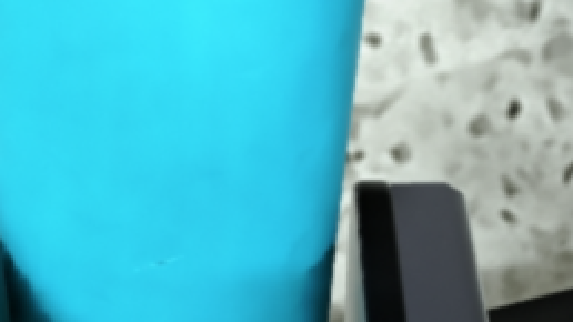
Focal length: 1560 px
Between the spot at <214, 225> and the spot at <436, 132>, the object deeper in the scene is the spot at <436, 132>.
The segment joining the spot at <169, 214> and the spot at <238, 1> has a length of 1 cm.
From the viewpoint of this photo, the spot at <116, 229> is 8 cm away.
Going straight from the spot at <116, 229> to the spot at <436, 132> covers 11 cm.
